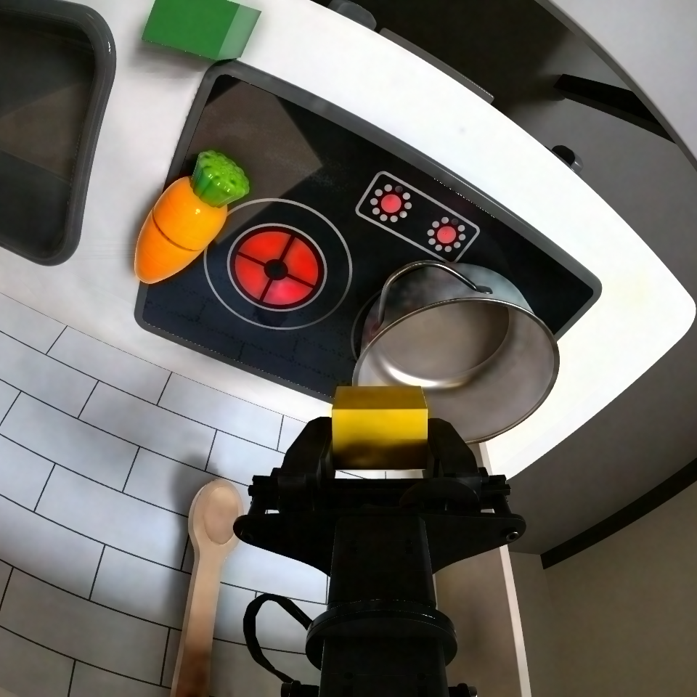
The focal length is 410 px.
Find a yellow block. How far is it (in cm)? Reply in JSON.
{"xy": [372, 420], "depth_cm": 16.4}
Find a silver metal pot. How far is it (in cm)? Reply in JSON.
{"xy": [468, 375], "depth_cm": 29.5}
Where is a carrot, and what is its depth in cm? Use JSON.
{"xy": [207, 195], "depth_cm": 17.3}
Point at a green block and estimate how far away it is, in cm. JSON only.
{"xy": [189, 30], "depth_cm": 12.0}
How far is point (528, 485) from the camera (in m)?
1.517
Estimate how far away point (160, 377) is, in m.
0.288
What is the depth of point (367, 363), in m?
0.267
